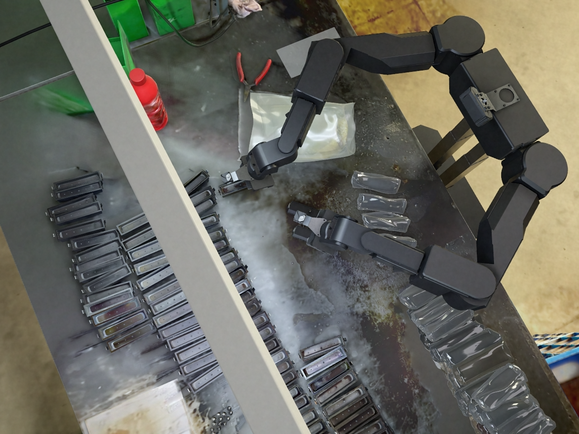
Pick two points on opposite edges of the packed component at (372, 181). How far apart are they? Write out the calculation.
Actual span ≈ 14.5 cm
Edges: (351, 178), (399, 186)
Span in the image = √((399 - 351)² + (186 - 178)²) = 49 px
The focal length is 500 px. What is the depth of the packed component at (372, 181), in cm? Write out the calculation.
Distance from the camera = focal length · actual span / span in the image = 500 · 14.5 / 49 = 148.0 cm
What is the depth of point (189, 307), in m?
1.36
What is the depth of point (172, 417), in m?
1.31
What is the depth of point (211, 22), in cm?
158.8
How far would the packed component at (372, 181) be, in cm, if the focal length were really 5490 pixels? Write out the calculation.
Distance from the camera = focal length · actual span / span in the image = 5490 · 14.5 / 49 = 1624.6 cm
